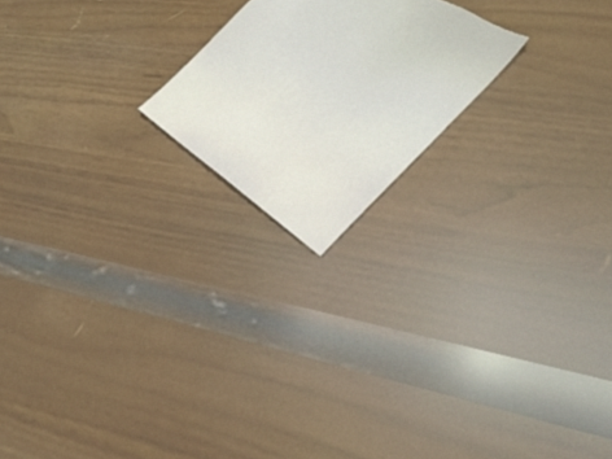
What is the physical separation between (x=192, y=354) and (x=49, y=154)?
168 millimetres

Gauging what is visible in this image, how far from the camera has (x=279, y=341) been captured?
37.7 cm

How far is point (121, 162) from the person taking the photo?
0.448 metres

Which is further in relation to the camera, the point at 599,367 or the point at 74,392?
the point at 74,392

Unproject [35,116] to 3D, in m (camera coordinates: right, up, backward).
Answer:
(-0.173, 0.073, -0.480)

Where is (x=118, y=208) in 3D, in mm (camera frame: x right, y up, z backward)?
(-107, 12, -433)

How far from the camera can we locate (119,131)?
45.8cm

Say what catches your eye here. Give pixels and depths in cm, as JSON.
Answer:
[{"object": "white square sheet", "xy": [324, 56], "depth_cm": 44.8}]

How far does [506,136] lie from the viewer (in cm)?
40.2

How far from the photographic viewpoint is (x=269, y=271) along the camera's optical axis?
1.298ft

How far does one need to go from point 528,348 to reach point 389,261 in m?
0.072

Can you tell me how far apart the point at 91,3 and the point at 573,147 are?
12.50 inches

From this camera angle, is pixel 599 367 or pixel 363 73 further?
pixel 363 73

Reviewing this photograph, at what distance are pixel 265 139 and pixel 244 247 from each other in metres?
0.064

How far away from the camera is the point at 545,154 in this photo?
39.4 cm

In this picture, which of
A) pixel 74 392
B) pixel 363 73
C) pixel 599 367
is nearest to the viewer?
pixel 599 367

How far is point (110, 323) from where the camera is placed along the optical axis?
40.1 cm

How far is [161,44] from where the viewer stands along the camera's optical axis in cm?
48.3
